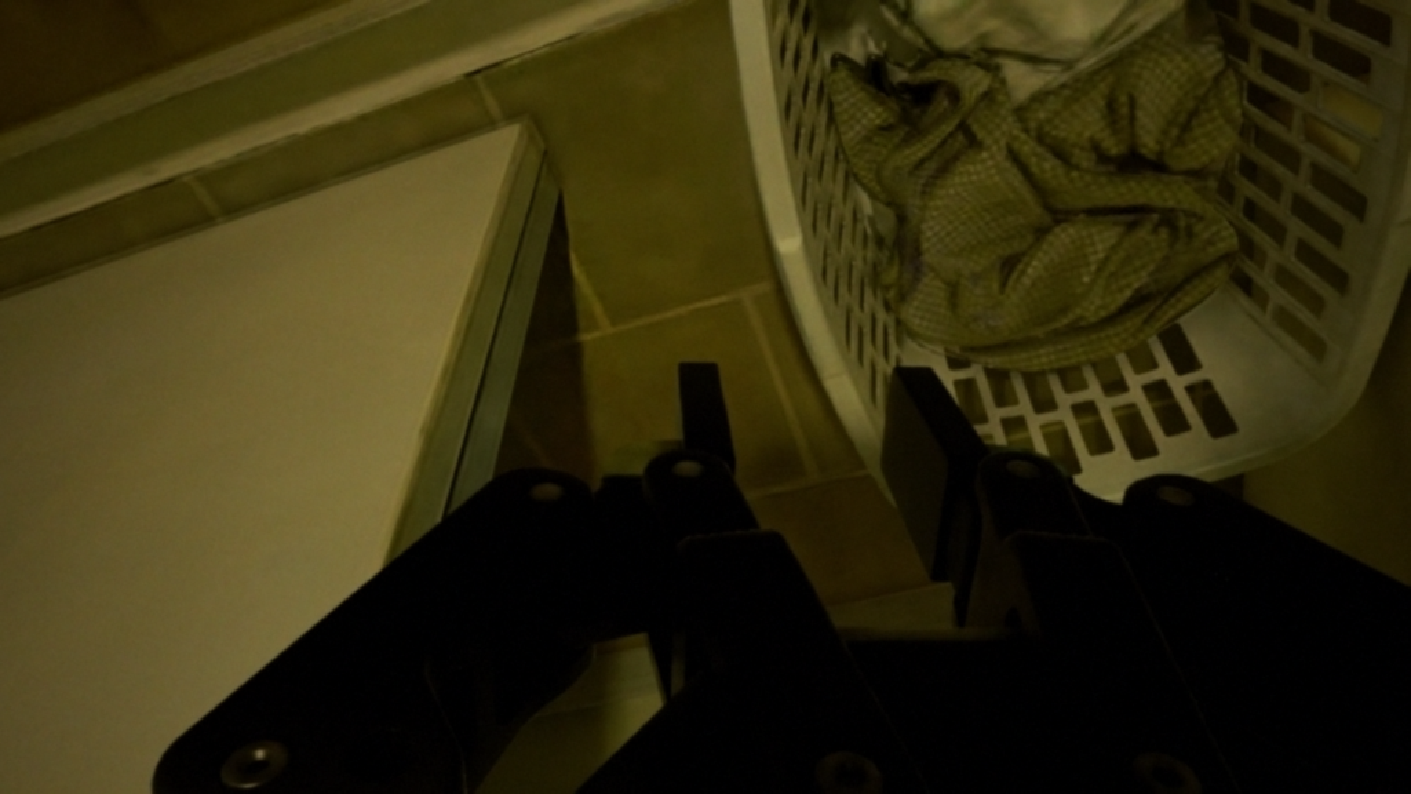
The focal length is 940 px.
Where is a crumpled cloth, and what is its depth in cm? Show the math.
Location: (1016, 221)
Edge pixels: (843, 144), (1166, 327)
Size in pixels = √((1166 − 843)² + (327 − 144)²) = 371 px
Actual size ≈ 34.2 cm
Distance from the camera = focal length × actual size / size in pixels = 940 × 34.2 / 371 = 86.7 cm
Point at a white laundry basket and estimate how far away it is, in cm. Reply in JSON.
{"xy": [1280, 374], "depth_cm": 80.4}
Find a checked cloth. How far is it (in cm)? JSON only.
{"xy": [1191, 130], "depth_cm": 73.1}
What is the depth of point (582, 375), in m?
1.054
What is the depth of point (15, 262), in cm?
95.5
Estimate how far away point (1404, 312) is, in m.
0.698
